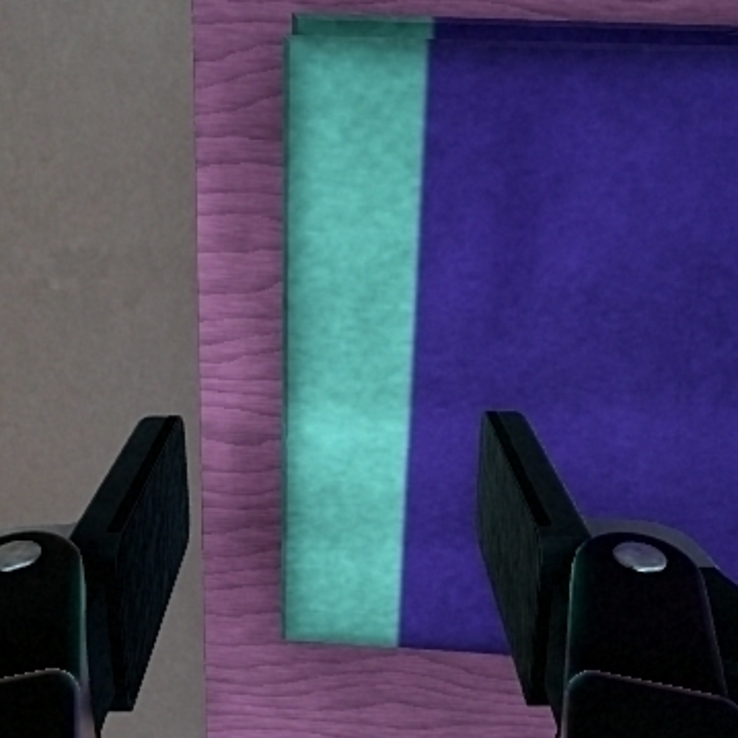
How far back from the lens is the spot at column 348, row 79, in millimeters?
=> 132 mm or so.
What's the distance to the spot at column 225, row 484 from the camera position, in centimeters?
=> Roughly 16.7 cm.
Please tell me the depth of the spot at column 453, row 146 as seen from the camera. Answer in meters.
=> It's about 0.137 m away.
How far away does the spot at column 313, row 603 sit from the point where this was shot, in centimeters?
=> The depth is 16.7 cm.
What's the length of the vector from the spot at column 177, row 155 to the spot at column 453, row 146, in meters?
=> Roughly 0.109 m.
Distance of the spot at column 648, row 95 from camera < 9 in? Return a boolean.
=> true
